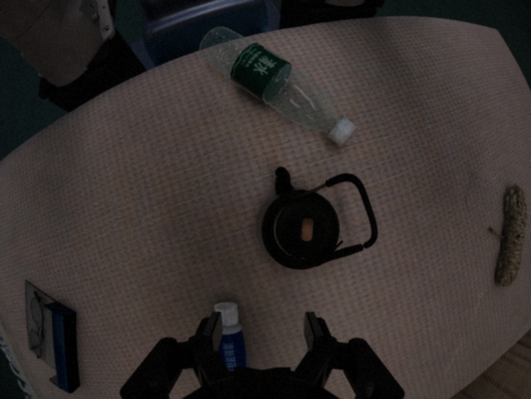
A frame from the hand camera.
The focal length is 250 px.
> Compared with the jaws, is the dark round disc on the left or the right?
right
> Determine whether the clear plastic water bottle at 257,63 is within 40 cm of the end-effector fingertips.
yep
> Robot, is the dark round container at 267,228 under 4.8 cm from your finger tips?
nope
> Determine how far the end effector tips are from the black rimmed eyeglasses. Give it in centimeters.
42.2 cm
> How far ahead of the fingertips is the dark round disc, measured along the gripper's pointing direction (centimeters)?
6.6 cm
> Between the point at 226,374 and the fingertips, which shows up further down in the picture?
the point at 226,374
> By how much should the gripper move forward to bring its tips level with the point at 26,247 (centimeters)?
12.2 cm
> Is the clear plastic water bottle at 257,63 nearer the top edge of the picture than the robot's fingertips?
yep
